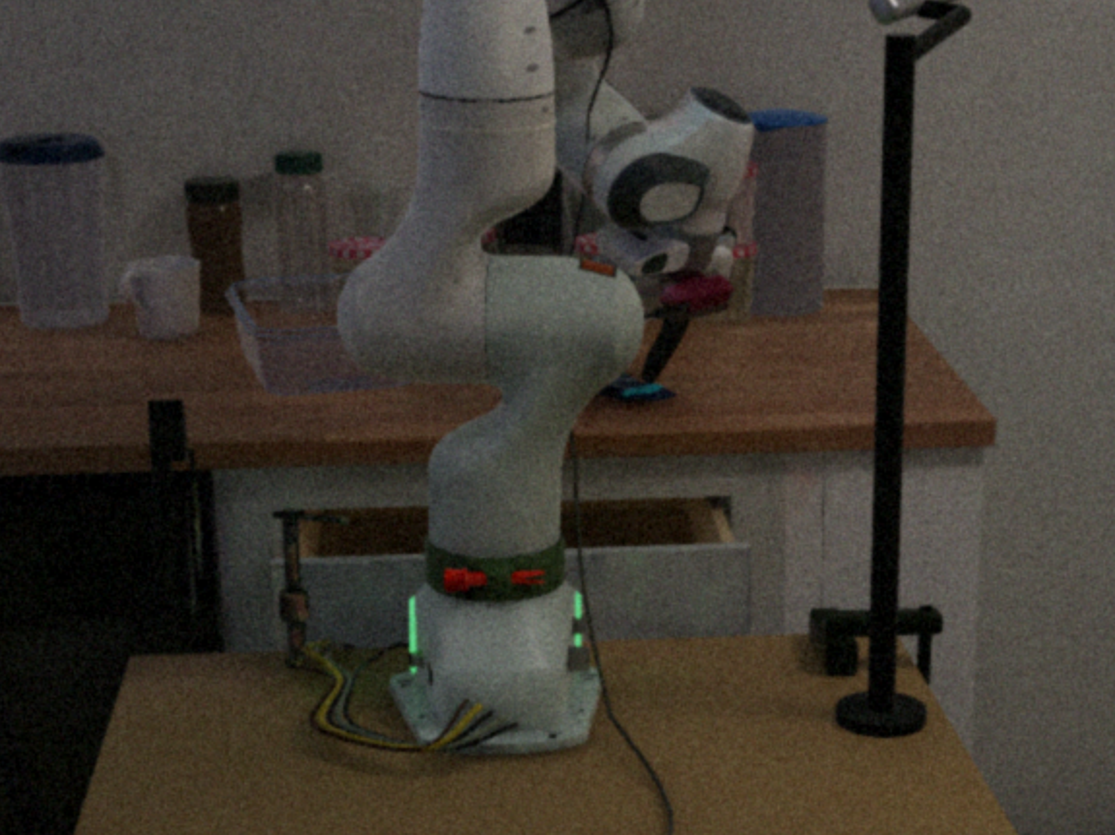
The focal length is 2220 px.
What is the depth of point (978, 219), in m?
2.93
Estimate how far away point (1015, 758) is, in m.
3.21
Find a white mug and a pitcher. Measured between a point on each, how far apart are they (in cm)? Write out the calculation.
White mug: pixel (154, 285), depth ~ 260.2 cm
Pitcher: pixel (41, 196), depth ~ 261.7 cm
Offset in the image plane ~ 17.3 cm
Depth offset = 261.7 - 260.2 = 1.5 cm
Straight-line distance = sqrt(offset in the image plane**2 + depth offset**2) = sqrt(17.3**2 + 1.5**2) = 17.4 cm
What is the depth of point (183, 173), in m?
2.78
